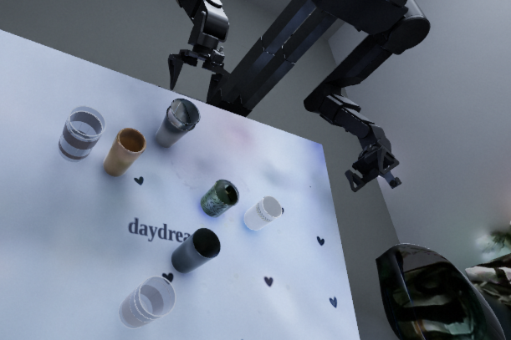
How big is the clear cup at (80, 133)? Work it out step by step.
Real size ≈ 13.6 cm
Endpoints: (67, 160), (94, 107)
Apparent size = √((94 − 67)² + (160 − 107)²) = 59 px
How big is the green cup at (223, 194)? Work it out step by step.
Real size ≈ 10.3 cm
Endpoints: (205, 213), (234, 184)
Apparent size = √((234 − 205)² + (213 − 184)²) = 41 px
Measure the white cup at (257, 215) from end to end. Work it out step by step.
Real size ≈ 10.5 cm
Endpoints: (245, 223), (279, 202)
Apparent size = √((279 − 245)² + (223 − 202)²) = 40 px
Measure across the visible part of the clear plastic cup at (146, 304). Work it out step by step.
Real size ≈ 7.4 cm
Endpoints: (133, 289), (160, 318)
Apparent size = √((160 − 133)² + (318 − 289)²) = 40 px
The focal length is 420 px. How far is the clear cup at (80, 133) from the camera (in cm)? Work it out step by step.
Depth = focal length × real size ÷ apparent size = 420 × 13.6 ÷ 59 = 96.8 cm
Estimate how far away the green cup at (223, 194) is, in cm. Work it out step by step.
Depth = focal length × real size ÷ apparent size = 420 × 10.3 ÷ 41 = 105.5 cm
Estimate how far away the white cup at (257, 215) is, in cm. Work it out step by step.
Depth = focal length × real size ÷ apparent size = 420 × 10.5 ÷ 40 = 110.2 cm
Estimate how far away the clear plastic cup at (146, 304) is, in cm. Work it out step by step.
Depth = focal length × real size ÷ apparent size = 420 × 7.4 ÷ 40 = 77.7 cm
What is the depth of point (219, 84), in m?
1.035
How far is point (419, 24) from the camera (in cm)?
120.3
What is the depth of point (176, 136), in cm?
106.3
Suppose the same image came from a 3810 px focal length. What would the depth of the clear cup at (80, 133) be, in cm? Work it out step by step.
Depth = focal length × real size ÷ apparent size = 3810 × 13.6 ÷ 59 = 878.2 cm
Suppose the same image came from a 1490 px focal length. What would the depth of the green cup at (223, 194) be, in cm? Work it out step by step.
Depth = focal length × real size ÷ apparent size = 1490 × 10.3 ÷ 41 = 374.3 cm
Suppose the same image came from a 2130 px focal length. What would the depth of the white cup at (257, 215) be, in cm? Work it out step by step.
Depth = focal length × real size ÷ apparent size = 2130 × 10.5 ÷ 40 = 559.1 cm
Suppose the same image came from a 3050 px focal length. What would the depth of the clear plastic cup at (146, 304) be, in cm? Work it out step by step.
Depth = focal length × real size ÷ apparent size = 3050 × 7.4 ÷ 40 = 564.2 cm
